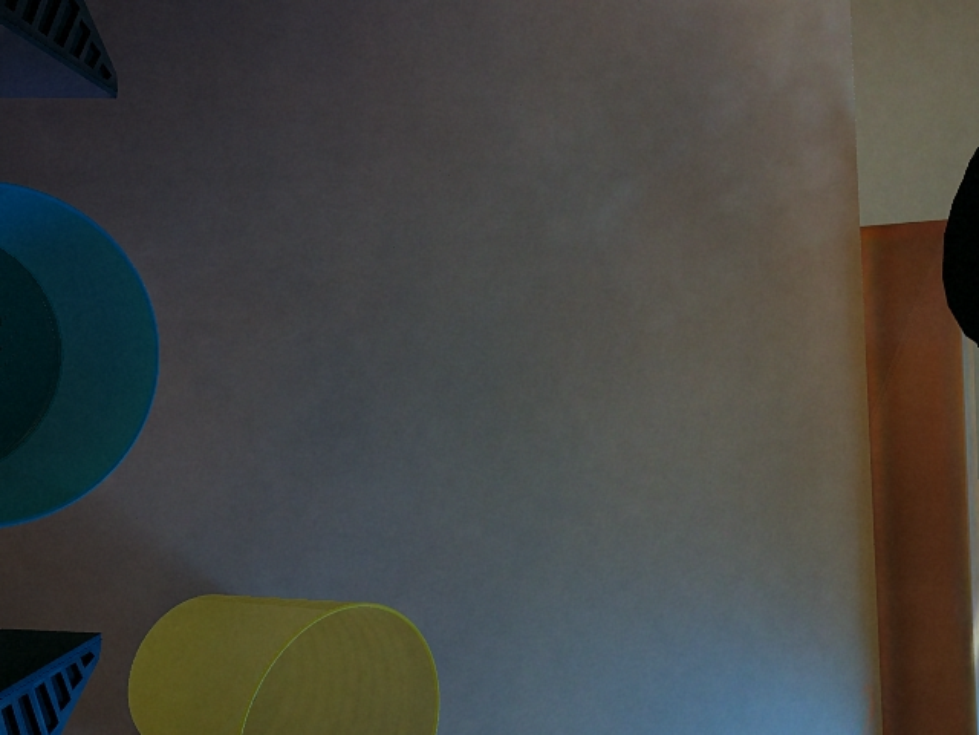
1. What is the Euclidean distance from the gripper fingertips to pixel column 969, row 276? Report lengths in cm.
19.6 cm
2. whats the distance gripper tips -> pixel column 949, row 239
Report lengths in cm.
19.7 cm
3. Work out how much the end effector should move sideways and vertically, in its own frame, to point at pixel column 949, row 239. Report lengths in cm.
right by 18.9 cm and up by 3.0 cm
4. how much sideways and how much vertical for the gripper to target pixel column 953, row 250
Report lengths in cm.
right by 18.9 cm and up by 2.7 cm
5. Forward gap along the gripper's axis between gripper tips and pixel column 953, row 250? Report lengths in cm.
4.7 cm
